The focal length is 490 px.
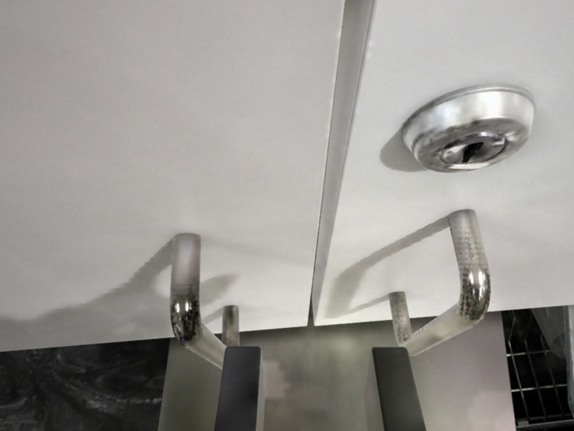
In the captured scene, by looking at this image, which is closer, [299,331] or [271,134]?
[271,134]

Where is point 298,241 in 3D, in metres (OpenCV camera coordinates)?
(0.004, 0.008, 0.151)

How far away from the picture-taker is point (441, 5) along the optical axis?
6.4 centimetres

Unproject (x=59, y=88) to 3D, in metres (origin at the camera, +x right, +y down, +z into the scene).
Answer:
(-0.035, -0.019, 0.075)

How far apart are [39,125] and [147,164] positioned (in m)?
0.021

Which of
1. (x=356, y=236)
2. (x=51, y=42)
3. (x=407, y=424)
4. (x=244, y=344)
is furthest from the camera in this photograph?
(x=244, y=344)

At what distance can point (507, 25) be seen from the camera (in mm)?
69

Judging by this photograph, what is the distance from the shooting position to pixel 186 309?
129 millimetres

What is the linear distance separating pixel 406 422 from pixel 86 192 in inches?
3.17

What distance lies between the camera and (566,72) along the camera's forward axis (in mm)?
80

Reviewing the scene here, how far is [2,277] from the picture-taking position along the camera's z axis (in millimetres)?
162

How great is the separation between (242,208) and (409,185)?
4.2 cm

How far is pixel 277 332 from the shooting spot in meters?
0.319

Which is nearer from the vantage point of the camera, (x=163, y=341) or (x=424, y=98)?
(x=424, y=98)

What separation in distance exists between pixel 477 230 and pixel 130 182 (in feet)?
0.301

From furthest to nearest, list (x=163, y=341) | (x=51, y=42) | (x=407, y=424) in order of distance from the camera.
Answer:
(x=163, y=341) > (x=407, y=424) > (x=51, y=42)

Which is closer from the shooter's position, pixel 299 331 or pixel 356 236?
pixel 356 236

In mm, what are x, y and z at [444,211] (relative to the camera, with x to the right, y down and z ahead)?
(45, -1, 137)

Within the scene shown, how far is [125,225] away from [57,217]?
0.63 inches

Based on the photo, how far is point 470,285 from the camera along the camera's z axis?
0.428ft

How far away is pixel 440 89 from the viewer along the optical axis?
3.23 inches

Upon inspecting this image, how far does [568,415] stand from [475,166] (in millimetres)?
704

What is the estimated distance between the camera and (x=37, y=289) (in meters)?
0.179
